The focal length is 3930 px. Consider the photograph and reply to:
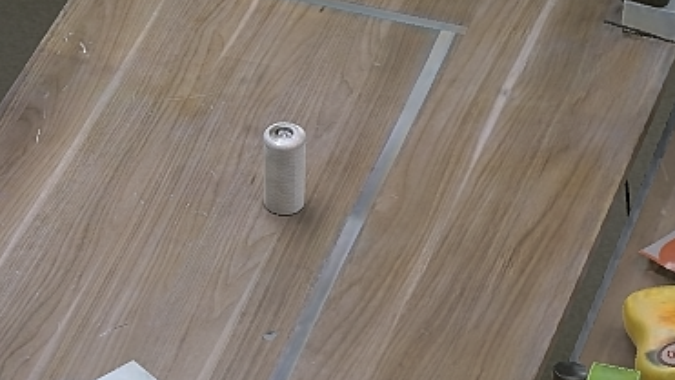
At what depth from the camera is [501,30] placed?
4.81 meters

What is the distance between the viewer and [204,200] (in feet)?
14.90

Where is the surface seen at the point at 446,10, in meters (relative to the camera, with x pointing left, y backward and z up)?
(-0.134, -4.840, 0.221)

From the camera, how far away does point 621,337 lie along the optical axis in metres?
4.43

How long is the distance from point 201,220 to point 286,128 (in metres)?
0.15

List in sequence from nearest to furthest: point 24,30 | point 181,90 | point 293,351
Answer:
point 293,351 < point 181,90 < point 24,30

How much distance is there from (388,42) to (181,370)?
2.126 ft

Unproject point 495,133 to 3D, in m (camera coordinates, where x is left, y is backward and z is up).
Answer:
(-0.187, -4.649, 0.067)

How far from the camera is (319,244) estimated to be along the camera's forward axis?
448.5 centimetres

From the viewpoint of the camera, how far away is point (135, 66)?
474.1cm

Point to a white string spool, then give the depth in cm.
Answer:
(290,195), 450.5 cm

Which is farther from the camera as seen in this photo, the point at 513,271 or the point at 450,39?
the point at 450,39

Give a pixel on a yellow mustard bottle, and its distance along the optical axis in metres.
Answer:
(657,313), 4.377 metres

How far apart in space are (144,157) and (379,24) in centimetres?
38.5

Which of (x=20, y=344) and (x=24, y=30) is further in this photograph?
(x=24, y=30)

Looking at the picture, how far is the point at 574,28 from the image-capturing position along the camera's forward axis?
4815 mm

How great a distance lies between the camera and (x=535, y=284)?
4.44 meters

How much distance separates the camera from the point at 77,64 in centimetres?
474.2

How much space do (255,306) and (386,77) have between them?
1.483ft
